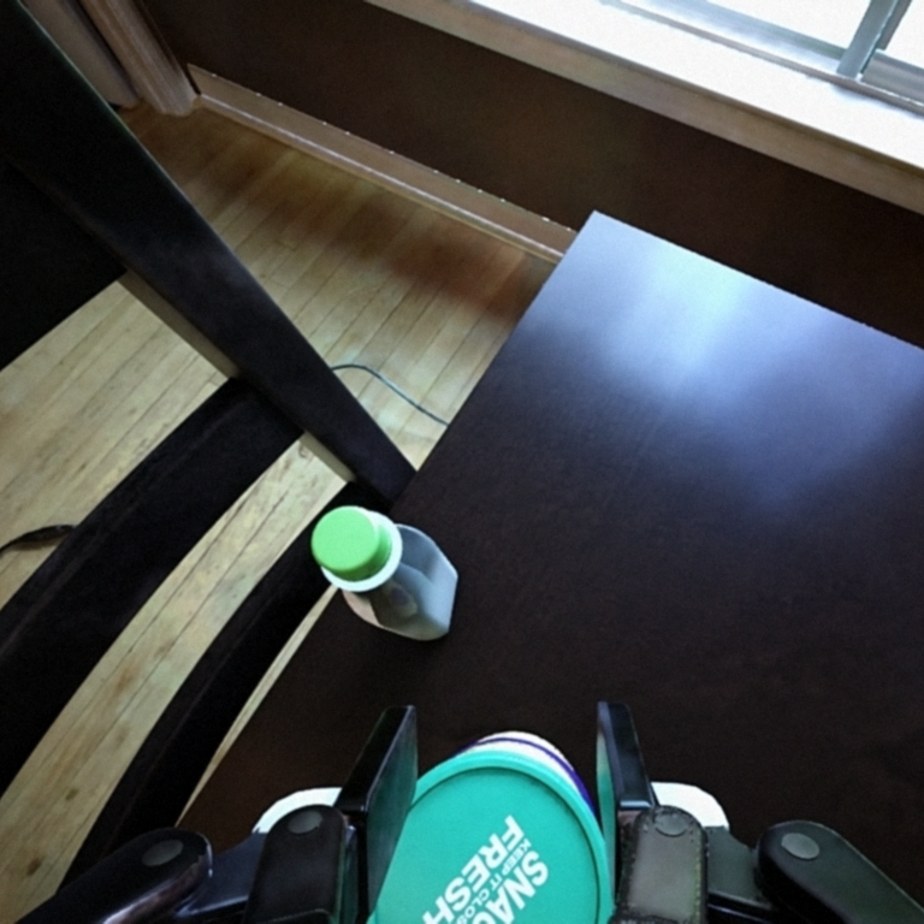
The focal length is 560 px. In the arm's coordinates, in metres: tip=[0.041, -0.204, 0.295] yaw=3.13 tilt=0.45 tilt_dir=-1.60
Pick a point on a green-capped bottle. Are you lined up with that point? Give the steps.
Green-capped bottle: at (350, 543)
Where the gripper would land: (527, 706)
Gap right in the picture ≈ -0.061 m
Gap up in the picture ≈ 0.059 m
Picture right, in the arm's axes = (cos(yaw), sin(yaw)) = (cos(3.13), sin(3.13)) = (-1.000, 0.012)
Picture up, in the arm's axes = (-sin(yaw), cos(yaw)) = (-0.012, -1.000)
Move = gap right * picture right + gap up * picture up = -0.061 * (-1.000, 0.012) + 0.059 * (-0.012, -1.000) = (0.060, -0.060) m
Target = tip + move = (0.041, -0.204) + (0.060, -0.060) = (0.101, -0.264) m
Length of the move = sqrt(0.060^2 + (-0.060)^2) = 0.085 m
Lined up (within 0.02 m)? 0.085 >= 0.02, so no
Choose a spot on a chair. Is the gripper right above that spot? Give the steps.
Chair: at (23, 234)
Where the gripper would land: (527, 706)
Gap right in the picture ≈ -0.168 m
Gap up in the picture ≈ 0.154 m
Picture right, in the arm's axes = (cos(yaw), sin(yaw)) = (cos(3.13), sin(3.13)) = (-1.000, 0.012)
Picture up, in the arm's axes = (-sin(yaw), cos(yaw)) = (-0.012, -1.000)
Move = gap right * picture right + gap up * picture up = -0.168 * (-1.000, 0.012) + 0.154 * (-0.012, -1.000) = (0.166, -0.156) m
Target = tip + move = (0.041, -0.204) + (0.166, -0.156) = (0.207, -0.360) m
Length of the move = sqrt(0.166^2 + (-0.156)^2) = 0.228 m
Lined up (within 0.02 m)? 0.228 >= 0.02, so no
